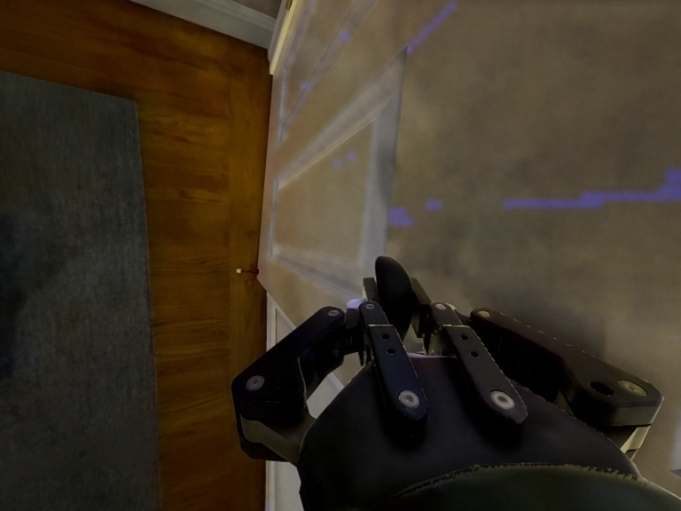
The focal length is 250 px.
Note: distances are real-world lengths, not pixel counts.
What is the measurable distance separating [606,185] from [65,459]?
136.5 centimetres

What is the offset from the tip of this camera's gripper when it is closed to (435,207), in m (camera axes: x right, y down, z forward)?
(0.038, -0.061, 0.016)

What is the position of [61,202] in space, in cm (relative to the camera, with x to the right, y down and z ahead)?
(-82.2, -15.6, 72.5)

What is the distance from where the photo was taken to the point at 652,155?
9.3cm

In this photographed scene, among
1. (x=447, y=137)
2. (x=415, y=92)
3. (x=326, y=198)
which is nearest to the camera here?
(x=447, y=137)

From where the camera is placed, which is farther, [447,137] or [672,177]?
[447,137]

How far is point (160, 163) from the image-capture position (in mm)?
825

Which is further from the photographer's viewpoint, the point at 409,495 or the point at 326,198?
the point at 326,198

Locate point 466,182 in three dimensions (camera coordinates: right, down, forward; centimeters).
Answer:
(8.4, -4.8, 16.3)

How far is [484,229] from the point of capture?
0.491ft

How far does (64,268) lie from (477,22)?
3.619ft

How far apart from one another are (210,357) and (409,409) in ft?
3.531

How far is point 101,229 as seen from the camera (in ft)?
2.522

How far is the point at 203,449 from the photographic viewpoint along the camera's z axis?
958 mm

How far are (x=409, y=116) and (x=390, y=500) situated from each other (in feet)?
0.813

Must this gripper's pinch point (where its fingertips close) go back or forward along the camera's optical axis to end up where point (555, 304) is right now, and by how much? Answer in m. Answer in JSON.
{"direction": "back", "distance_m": 0.052}

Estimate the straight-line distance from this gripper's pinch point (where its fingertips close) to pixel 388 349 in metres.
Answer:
0.084

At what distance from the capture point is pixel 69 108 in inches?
28.21

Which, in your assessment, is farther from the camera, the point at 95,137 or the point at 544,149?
the point at 95,137

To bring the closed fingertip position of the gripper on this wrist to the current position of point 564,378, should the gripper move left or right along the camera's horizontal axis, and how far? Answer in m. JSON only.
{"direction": "right", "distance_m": 0.044}

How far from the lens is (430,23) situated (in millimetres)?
202

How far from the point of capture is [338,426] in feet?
0.220

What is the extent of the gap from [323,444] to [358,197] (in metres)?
0.257

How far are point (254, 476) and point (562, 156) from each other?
1451 mm

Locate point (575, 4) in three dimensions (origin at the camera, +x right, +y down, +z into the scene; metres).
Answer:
(0.112, -0.119, 0.117)

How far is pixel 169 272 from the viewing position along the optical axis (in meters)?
0.862

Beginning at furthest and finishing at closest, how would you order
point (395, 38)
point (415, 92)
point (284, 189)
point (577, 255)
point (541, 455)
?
point (284, 189), point (395, 38), point (415, 92), point (577, 255), point (541, 455)
